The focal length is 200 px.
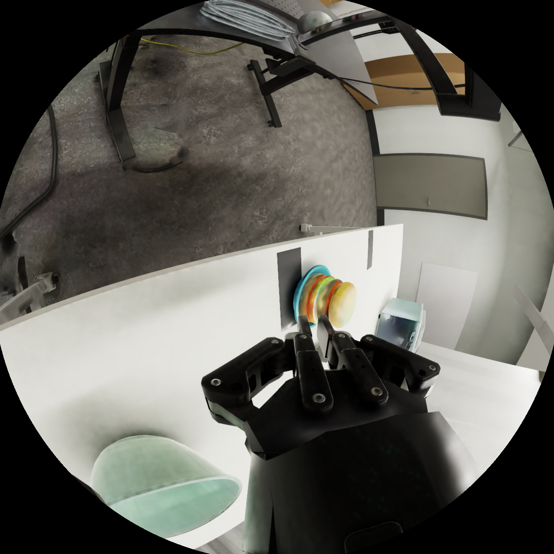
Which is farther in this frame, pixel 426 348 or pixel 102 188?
pixel 426 348

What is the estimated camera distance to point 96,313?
96 mm

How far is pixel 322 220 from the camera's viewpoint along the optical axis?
1.772 meters

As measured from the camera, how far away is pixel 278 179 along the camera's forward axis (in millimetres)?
1270

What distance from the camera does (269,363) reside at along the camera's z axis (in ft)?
0.375

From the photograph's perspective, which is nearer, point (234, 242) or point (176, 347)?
point (176, 347)

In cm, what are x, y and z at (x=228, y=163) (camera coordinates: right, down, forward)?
(-27.4, -64.2, 96.4)

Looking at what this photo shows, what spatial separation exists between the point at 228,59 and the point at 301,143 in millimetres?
924

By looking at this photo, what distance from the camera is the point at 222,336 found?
0.185m

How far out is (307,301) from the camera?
24.6 cm

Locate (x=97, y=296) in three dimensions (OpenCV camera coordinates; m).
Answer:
(-0.125, 0.014, 0.096)

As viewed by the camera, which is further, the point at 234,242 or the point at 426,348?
the point at 426,348

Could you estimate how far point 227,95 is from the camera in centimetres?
81.2

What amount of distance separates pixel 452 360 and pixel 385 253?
56.87 inches

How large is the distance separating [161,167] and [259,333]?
2.981 ft

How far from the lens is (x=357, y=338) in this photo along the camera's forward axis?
559 mm

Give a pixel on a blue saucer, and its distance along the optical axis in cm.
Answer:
(323, 271), 28.4 cm

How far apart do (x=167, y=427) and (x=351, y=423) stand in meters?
0.197
